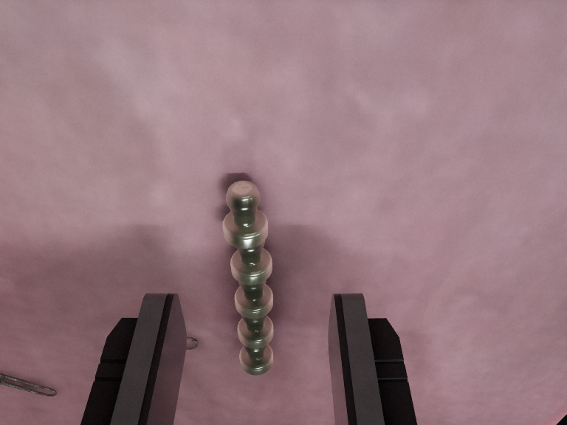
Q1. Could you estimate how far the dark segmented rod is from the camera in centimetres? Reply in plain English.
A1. It's about 12.8 cm away.

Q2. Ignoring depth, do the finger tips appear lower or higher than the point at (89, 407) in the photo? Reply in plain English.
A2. The finger tips are higher in the photo.

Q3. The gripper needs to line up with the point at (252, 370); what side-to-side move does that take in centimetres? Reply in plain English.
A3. Approximately 0.4 cm left.

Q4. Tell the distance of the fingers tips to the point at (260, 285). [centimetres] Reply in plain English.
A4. Roughly 2.7 cm.

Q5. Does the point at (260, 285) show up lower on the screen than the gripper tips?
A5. Nope.

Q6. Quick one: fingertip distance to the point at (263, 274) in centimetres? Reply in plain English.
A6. I'd put it at 2.4 cm.

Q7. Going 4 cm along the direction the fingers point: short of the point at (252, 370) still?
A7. nope

